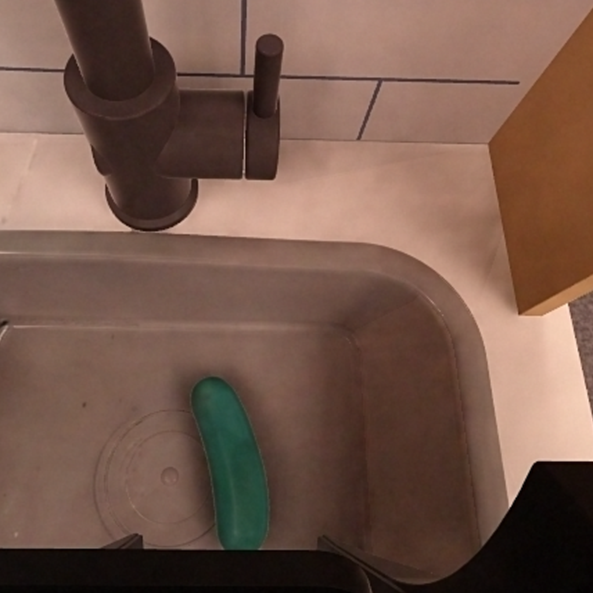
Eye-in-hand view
Q: Relative to the camera, is the tap lever located at (x=266, y=45) farther off than the point at (x=64, y=532)?
A: no
Q: Can you tell me which is farther away, the point at (x=428, y=305) or the point at (x=79, y=31)?
A: the point at (x=428, y=305)
Q: The point at (x=556, y=110): more than 0.11 m from the lens or not?
A: yes
Q: Say which is more distant from the camera: the point at (x=96, y=45) or the point at (x=577, y=239).
A: the point at (x=577, y=239)
